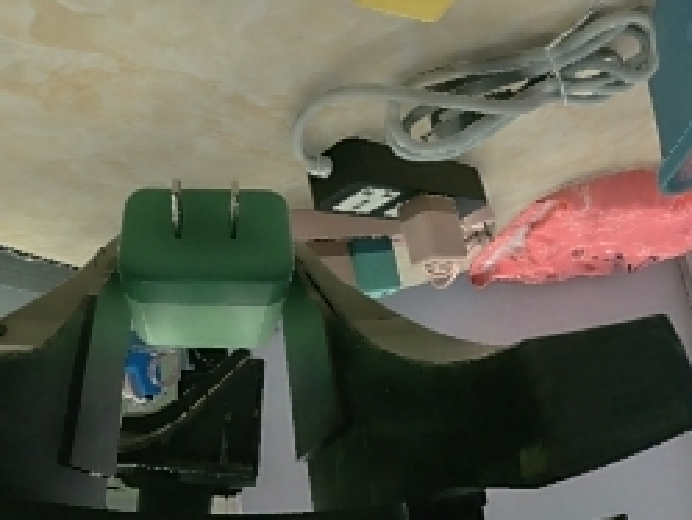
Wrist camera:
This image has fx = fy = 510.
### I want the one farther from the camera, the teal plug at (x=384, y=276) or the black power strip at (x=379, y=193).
the teal plug

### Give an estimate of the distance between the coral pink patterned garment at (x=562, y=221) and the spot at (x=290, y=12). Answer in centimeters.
48 centimeters

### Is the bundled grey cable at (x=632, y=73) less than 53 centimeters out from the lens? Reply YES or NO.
YES

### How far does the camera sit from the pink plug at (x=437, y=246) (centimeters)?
34 centimeters

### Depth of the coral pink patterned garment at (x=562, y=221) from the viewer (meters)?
0.57 meters

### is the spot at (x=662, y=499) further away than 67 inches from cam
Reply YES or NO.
NO

